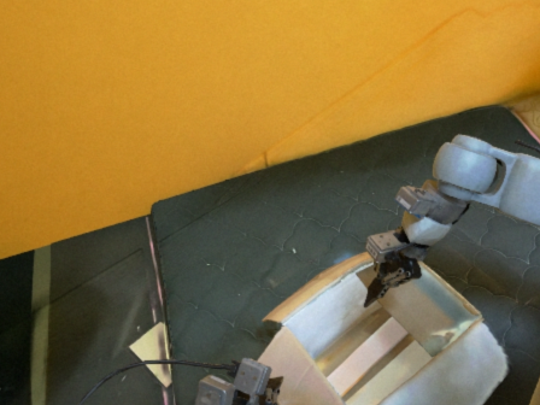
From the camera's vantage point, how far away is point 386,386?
120.2cm

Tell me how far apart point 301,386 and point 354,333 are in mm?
293

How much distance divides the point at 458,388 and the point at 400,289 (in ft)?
0.74

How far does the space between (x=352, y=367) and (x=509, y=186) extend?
559 millimetres

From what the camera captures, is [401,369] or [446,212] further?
[401,369]

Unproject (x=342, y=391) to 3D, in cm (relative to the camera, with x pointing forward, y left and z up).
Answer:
(121.9, -15.1, -39.0)

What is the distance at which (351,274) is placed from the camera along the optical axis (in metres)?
1.20

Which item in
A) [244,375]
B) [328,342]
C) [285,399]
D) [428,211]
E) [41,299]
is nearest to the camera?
[244,375]

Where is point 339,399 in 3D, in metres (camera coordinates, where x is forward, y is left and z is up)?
(1.013, -0.119, -0.338)

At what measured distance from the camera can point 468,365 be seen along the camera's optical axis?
3.398 feet

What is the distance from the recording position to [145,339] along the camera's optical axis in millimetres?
1451

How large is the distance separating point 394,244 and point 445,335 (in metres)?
0.27

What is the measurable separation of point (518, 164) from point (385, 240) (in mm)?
234

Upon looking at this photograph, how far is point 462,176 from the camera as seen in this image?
0.88 meters

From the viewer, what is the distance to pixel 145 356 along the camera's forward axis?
55.79 inches

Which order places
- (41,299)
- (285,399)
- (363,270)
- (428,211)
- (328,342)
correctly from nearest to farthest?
(428,211) < (285,399) < (363,270) < (328,342) < (41,299)

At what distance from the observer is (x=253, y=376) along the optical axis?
2.752 ft

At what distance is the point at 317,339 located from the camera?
1273 millimetres

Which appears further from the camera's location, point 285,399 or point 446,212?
point 285,399

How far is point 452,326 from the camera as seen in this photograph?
43.21 inches

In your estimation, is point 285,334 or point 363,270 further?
point 363,270

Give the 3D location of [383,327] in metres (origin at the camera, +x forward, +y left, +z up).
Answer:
(1.301, -0.253, -0.276)

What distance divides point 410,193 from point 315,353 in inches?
21.25
